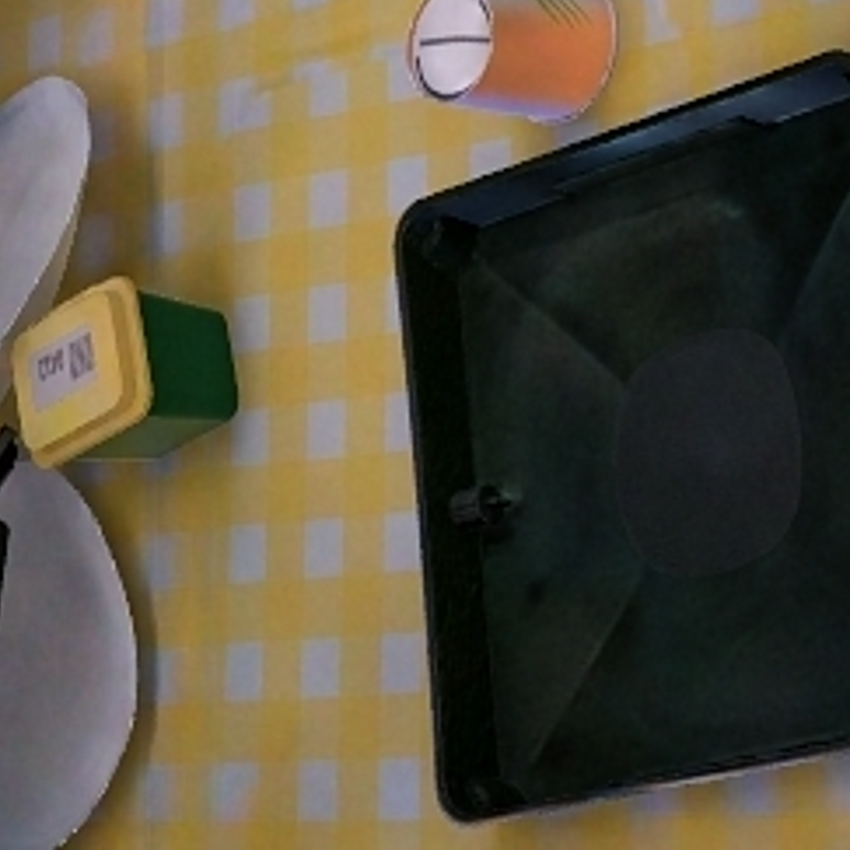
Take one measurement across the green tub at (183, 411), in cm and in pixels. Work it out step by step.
Real size ≈ 8.3 cm
Opposite edges: (141, 461), (205, 308)
Apparent size = sqrt((205 - 141)^2 + (461 - 308)^2) = 166 px
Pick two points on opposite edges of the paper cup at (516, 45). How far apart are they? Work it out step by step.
Real size ≈ 9.3 cm
Opposite edges: (406, 45), (618, 45)
Apparent size = 618 - 406 = 212 px
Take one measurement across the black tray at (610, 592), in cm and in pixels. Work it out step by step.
Real size ≈ 27.5 cm
Opposite edges: (636, 123), (718, 779)
Apparent size = sqrt((718 - 636)^2 + (779 - 123)^2) = 661 px
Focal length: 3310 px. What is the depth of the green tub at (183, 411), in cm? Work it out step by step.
Distance from the camera = focal length * real size / apparent size = 3310 * 8.3 / 166 = 165.5 cm
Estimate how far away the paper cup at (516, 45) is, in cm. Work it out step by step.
Distance from the camera = focal length * real size / apparent size = 3310 * 9.3 / 212 = 145.2 cm
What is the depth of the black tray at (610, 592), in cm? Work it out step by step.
Distance from the camera = focal length * real size / apparent size = 3310 * 27.5 / 661 = 137.7 cm
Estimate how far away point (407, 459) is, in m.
1.51
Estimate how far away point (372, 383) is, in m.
1.53
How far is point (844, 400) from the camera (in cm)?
134.1
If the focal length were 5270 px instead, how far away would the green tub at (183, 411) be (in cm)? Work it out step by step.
Distance from the camera = focal length * real size / apparent size = 5270 * 8.3 / 166 = 263.5 cm
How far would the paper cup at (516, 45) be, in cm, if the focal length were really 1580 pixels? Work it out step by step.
Distance from the camera = focal length * real size / apparent size = 1580 * 9.3 / 212 = 69.3 cm
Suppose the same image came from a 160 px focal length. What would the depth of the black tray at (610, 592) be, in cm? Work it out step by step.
Distance from the camera = focal length * real size / apparent size = 160 * 27.5 / 661 = 6.7 cm
